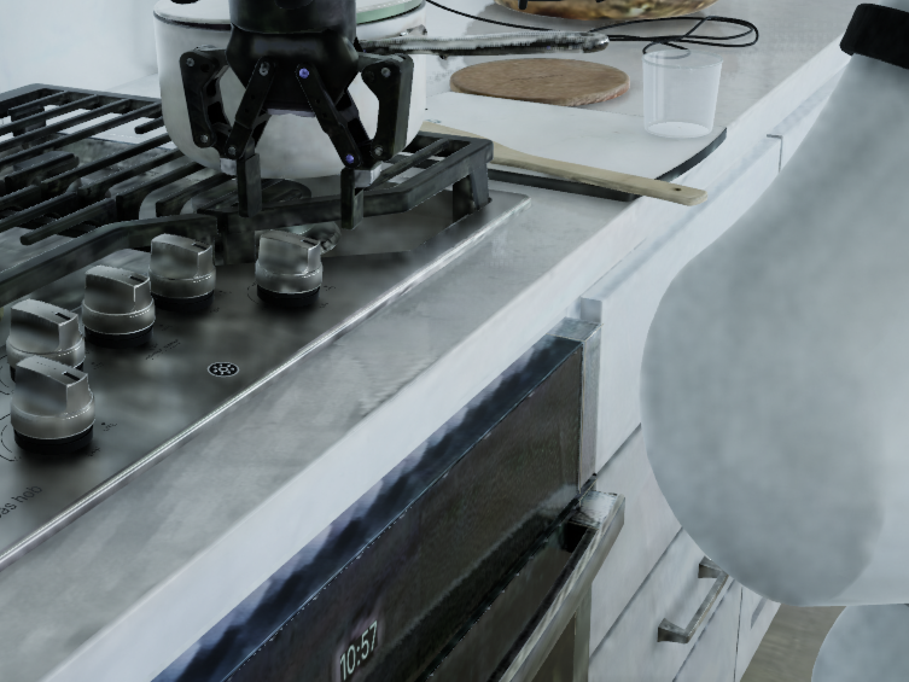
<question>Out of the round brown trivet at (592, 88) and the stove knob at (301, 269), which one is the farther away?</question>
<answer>round brown trivet</answer>
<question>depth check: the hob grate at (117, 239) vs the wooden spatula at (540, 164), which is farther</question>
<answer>wooden spatula</answer>
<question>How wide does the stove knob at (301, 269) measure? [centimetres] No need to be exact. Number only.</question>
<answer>4</answer>
